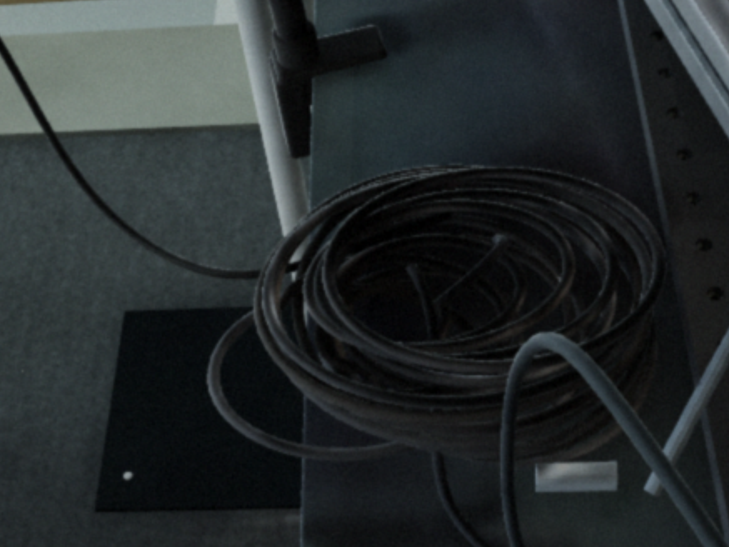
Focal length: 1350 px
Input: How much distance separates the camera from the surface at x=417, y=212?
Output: 1.8 feet
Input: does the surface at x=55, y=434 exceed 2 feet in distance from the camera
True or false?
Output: true
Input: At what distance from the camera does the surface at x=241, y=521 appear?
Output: 4.7 feet
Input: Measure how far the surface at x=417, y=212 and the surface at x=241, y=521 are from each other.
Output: 3.1 feet
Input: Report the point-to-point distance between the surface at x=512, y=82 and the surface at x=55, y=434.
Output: 3.4 feet
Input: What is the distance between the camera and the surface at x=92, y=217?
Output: 5.7 feet
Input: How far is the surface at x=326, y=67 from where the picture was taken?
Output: 2.2 feet
